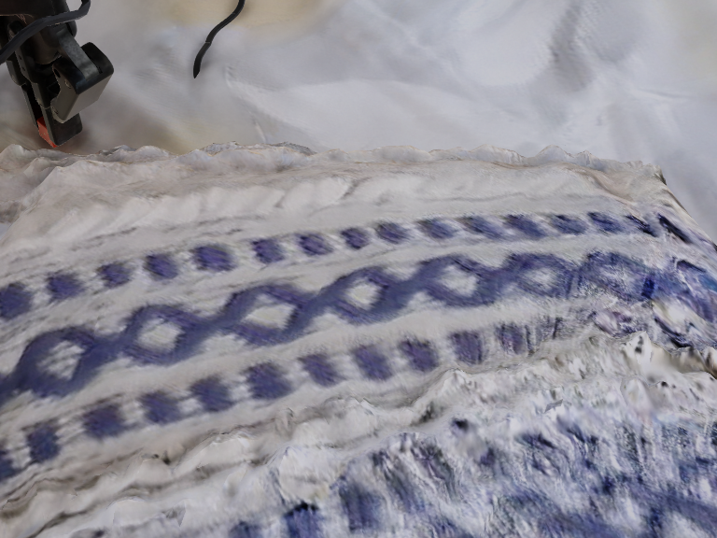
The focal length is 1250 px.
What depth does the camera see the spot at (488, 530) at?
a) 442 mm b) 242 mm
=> a)
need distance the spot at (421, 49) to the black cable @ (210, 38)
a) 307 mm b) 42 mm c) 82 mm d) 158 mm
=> d)
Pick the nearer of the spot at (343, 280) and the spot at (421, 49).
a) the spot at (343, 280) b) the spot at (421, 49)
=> a)
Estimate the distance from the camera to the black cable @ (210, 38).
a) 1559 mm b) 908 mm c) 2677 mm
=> b)
